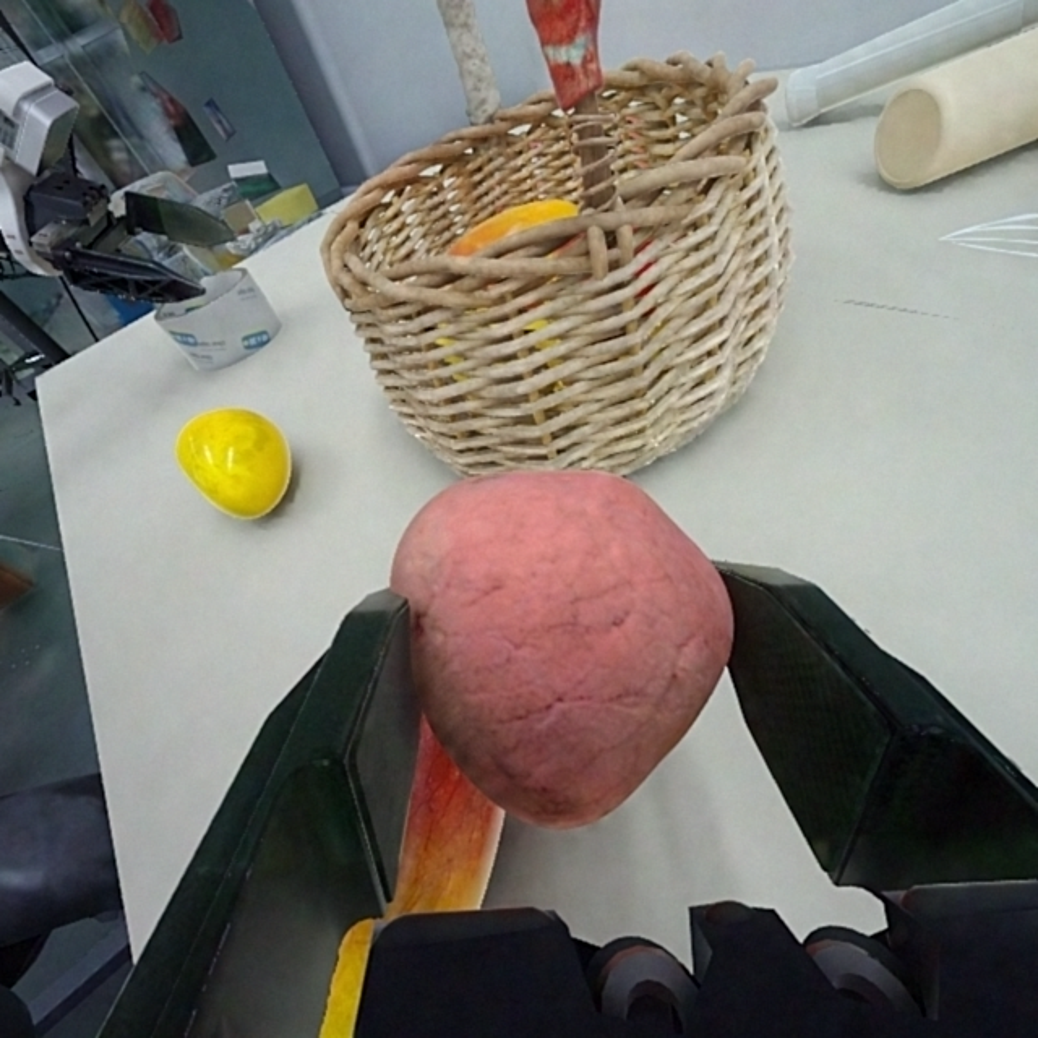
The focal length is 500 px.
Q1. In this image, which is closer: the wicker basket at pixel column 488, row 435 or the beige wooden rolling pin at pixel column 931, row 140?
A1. the wicker basket

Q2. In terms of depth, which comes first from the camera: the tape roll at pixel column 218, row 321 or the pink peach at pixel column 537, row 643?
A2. the pink peach

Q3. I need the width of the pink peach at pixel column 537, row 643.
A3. 52 millimeters

